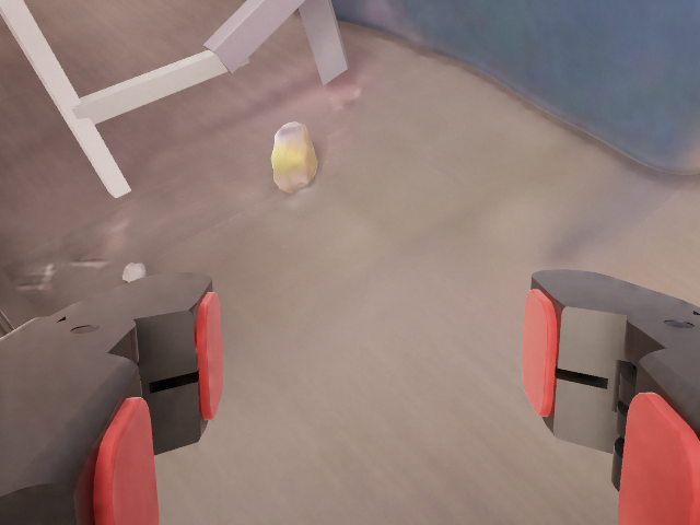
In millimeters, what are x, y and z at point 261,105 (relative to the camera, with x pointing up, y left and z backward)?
(318, 178, -1114)

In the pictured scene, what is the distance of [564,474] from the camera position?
0.648 meters

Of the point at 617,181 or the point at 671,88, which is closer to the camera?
the point at 671,88

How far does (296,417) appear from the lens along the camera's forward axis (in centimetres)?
69.8

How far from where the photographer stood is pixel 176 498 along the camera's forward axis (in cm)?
63.9

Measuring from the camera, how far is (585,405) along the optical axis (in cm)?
14.5

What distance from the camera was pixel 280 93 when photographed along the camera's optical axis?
113.9 centimetres

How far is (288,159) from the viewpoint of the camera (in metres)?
0.926

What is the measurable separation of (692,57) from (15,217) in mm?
1071

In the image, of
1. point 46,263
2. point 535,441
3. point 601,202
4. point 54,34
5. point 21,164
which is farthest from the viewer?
point 54,34

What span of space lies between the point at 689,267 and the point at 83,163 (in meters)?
1.039

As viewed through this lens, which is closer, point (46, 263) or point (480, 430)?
point (480, 430)

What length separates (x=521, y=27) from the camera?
96.3 cm

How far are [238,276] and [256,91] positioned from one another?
0.485 m

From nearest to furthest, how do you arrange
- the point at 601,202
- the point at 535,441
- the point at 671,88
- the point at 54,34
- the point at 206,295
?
the point at 206,295, the point at 535,441, the point at 671,88, the point at 601,202, the point at 54,34

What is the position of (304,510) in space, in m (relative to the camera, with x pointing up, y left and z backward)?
(-0.283, 0.052, -0.628)

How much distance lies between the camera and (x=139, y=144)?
1.042 m

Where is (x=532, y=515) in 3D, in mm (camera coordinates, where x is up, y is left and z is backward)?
(-286, -205, -620)

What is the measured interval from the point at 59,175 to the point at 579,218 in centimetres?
90.9

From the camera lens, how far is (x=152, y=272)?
84.9cm

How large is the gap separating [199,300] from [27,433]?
0.255 feet

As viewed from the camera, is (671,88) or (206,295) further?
(671,88)

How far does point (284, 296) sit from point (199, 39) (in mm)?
775
